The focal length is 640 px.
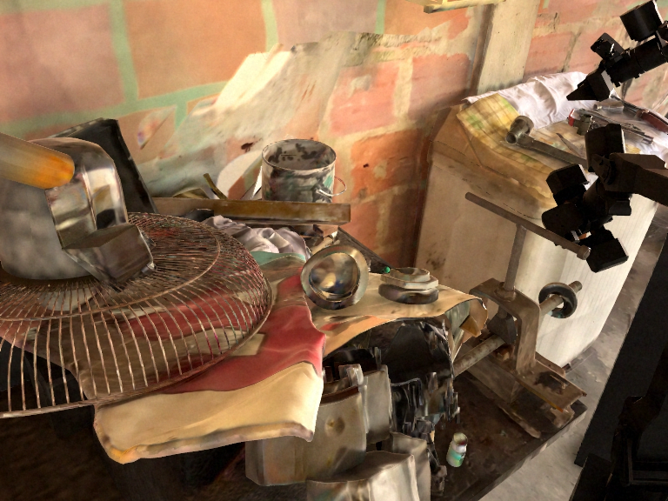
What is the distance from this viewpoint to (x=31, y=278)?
661 millimetres

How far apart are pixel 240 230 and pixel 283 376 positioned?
53.8 cm

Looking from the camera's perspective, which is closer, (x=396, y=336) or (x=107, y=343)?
(x=107, y=343)

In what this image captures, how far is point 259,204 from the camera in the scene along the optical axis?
122.9cm

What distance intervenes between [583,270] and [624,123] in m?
0.455

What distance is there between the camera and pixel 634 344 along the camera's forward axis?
1582 mm

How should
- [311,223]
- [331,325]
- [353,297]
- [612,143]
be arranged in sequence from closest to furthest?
[331,325], [353,297], [612,143], [311,223]

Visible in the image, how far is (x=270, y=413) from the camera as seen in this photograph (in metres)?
0.493

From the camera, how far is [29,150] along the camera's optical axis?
594 mm

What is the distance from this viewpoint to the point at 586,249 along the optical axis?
0.845m

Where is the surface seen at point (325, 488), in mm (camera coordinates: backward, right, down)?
(-561, -7, 208)

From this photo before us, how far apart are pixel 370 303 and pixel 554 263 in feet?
3.277

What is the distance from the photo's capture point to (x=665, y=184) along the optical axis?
796mm

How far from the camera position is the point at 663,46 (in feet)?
4.282

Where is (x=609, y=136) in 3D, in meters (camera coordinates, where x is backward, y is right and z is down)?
(-0.980, 0.421, -0.174)

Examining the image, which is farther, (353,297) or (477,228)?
(477,228)

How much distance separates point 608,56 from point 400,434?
1.051 m
